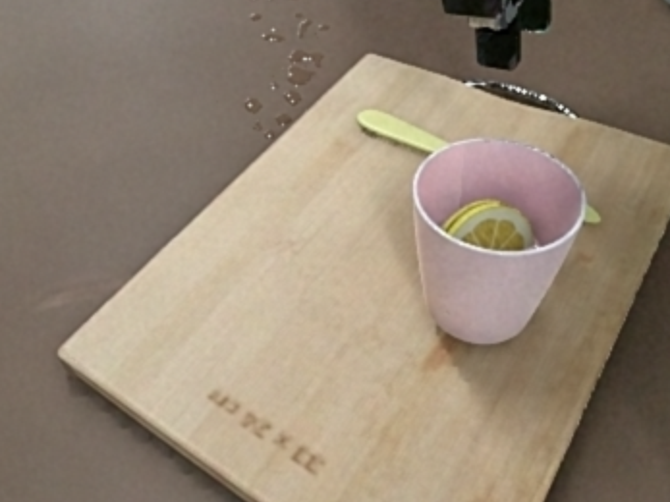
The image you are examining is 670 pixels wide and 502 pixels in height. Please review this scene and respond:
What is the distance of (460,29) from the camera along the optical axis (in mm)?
601

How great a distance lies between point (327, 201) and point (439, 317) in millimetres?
113

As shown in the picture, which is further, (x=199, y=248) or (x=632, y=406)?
(x=199, y=248)

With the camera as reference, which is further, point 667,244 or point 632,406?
point 667,244

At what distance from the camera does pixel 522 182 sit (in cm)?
36.3

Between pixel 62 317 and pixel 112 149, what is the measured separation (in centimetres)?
15.2

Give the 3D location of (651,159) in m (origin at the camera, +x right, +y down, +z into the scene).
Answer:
(0.197, -0.061, 0.465)

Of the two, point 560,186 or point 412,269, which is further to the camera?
point 412,269

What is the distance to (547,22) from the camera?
39.1 centimetres

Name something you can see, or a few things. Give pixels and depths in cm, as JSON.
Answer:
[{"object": "wooden cutting board", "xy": [371, 433], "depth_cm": 34.5}, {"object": "pink cup", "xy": [479, 300], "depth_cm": 33.7}]

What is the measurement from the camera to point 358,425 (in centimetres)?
34.8

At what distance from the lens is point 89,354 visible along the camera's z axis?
37.3cm

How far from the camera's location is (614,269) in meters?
0.41

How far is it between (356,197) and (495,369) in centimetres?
13.8

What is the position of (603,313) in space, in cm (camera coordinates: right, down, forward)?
(13.7, 3.0, 38.9)

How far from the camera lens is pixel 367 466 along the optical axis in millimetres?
335

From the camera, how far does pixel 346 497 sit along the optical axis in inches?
12.84

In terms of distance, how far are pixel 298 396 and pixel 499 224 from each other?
13.1 cm
